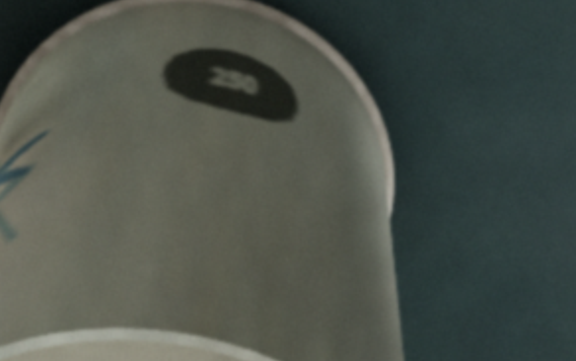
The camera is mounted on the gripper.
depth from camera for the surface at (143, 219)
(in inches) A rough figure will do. approximately 3 inches
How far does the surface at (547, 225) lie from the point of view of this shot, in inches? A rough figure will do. approximately 6 inches
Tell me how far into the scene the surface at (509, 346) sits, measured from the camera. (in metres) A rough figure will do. approximately 0.16 metres
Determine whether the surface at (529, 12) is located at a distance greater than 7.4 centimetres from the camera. yep
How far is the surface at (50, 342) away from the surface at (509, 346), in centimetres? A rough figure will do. approximately 12 centimetres
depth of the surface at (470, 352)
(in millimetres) approximately 165 millimetres
